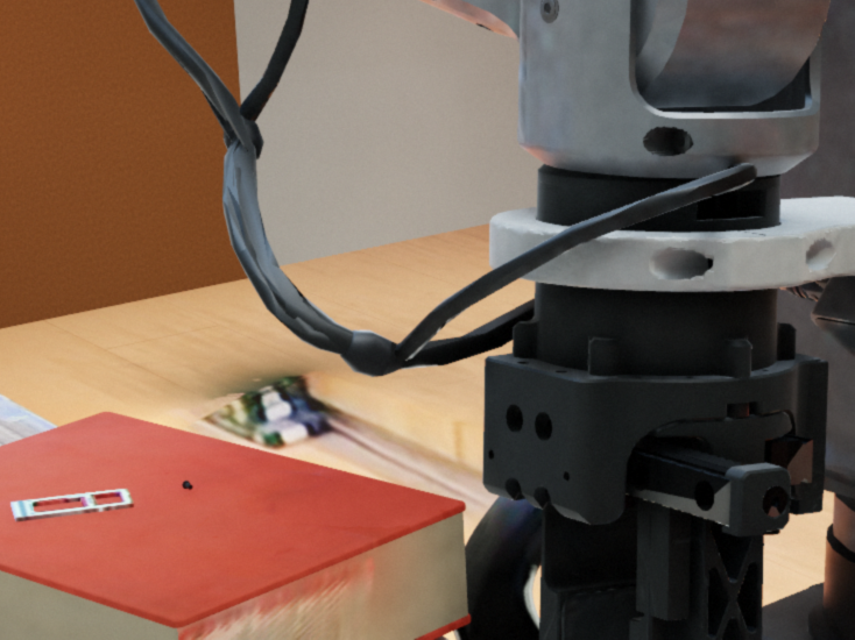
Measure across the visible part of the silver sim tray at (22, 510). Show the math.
Actual size ≈ 3.6 cm
Opposite edges: (13, 511), (131, 497)
Size in the image = √((131 − 13)² + (511 − 497)²) = 119 px
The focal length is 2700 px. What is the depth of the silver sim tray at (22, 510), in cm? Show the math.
Distance from the camera = focal length × actual size ÷ size in the image = 2700 × 3.6 ÷ 119 = 81.7 cm
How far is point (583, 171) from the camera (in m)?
0.53
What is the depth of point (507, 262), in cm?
52.0
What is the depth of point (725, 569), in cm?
53.6
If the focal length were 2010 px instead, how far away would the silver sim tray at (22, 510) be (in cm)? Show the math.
Distance from the camera = focal length × actual size ÷ size in the image = 2010 × 3.6 ÷ 119 = 60.8 cm
